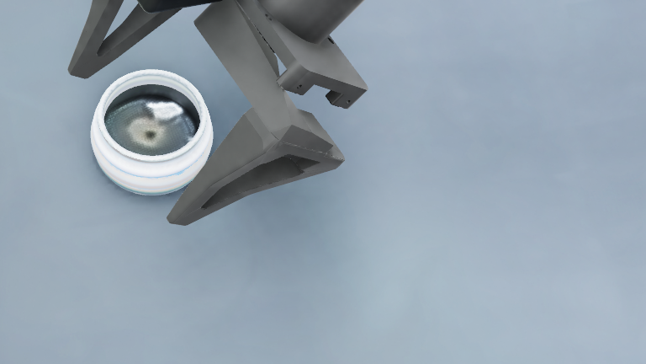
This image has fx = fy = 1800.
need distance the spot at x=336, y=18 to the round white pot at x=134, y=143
19.2cm

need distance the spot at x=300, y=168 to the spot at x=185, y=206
5.4cm

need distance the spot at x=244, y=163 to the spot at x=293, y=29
6.3cm

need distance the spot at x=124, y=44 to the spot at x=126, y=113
10.5cm

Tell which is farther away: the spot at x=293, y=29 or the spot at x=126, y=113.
The spot at x=126, y=113

